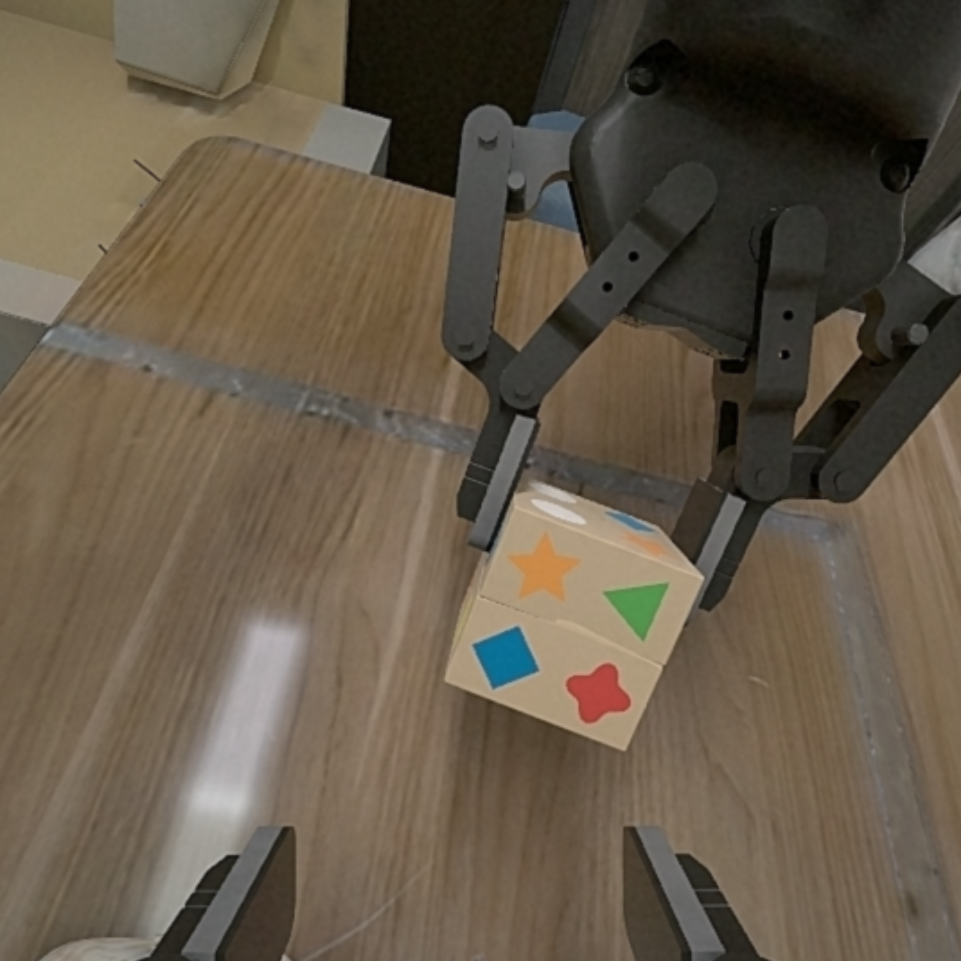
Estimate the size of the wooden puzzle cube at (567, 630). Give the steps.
Physical size ≈ 6.1 cm
Opposite edges: (534, 716), (614, 510)
Size in pixels = √((614 - 534)² + (716 - 510)²) = 221 px
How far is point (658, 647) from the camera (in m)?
0.16
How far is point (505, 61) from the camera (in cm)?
153.7
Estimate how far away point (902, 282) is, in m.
0.16
